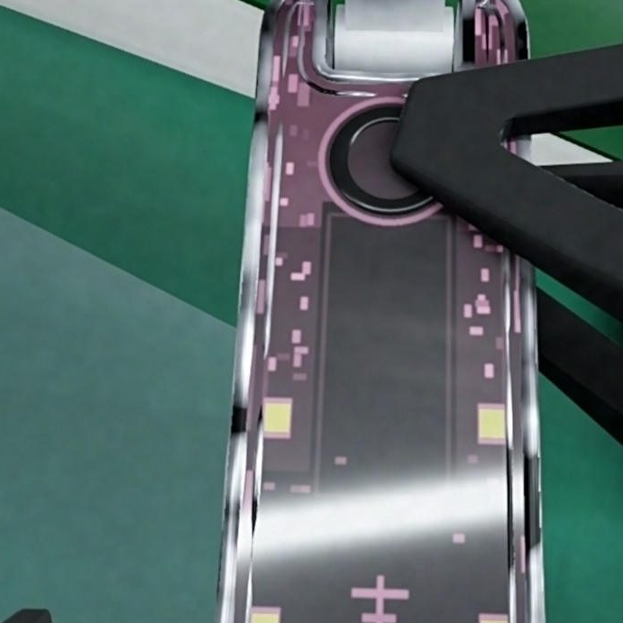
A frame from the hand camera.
**Question:** Tell me how far into the scene the spot at pixel <82, 146> sits, measured from the camera. (in centimetres)
**Answer:** 28.6 cm

**Question:** Tell me how far into the scene the soccer ball fan @ <398, 563> sits, measured from the camera. (in centimetres)
**Answer:** 12.1 cm

**Question:** Tell me how far into the scene the spot at pixel <287, 229> sits, measured from the camera. (in centimetres)
**Answer:** 13.9 cm

**Question:** Tell me how far into the scene the spot at pixel <431, 251> sits, measured from the camera. (in centimetres)
**Answer:** 13.6 cm

